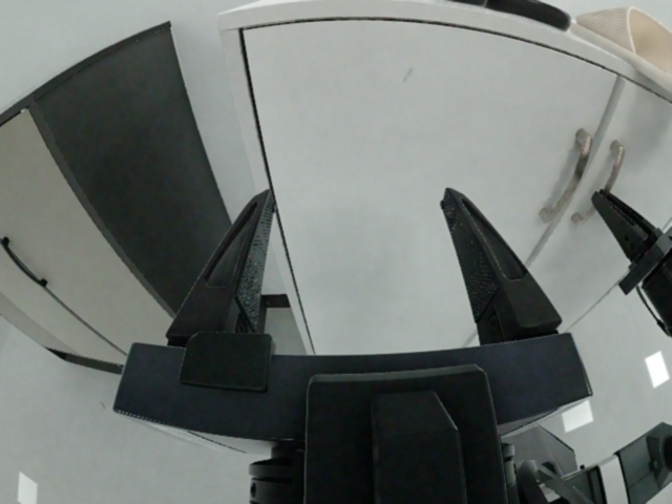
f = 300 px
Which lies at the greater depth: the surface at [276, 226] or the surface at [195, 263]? surface at [195, 263]
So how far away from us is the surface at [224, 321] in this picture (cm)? 6.9
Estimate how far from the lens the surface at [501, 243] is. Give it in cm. 8.9
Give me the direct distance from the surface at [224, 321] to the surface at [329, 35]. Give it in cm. 16.7
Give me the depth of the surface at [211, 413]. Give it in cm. 4.7
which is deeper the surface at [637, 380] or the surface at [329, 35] surface at [637, 380]
